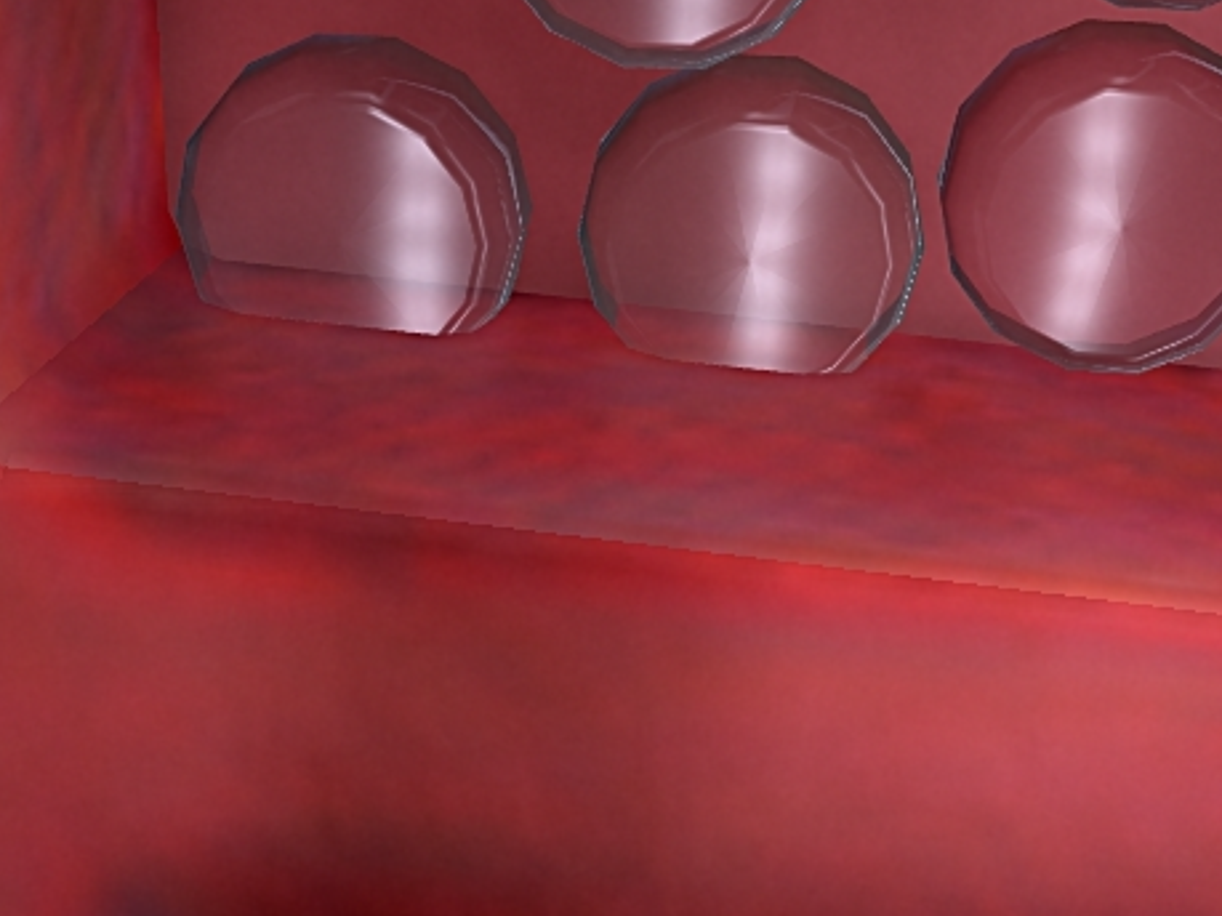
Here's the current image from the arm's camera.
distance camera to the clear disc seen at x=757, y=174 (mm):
96
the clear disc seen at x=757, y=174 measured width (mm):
14
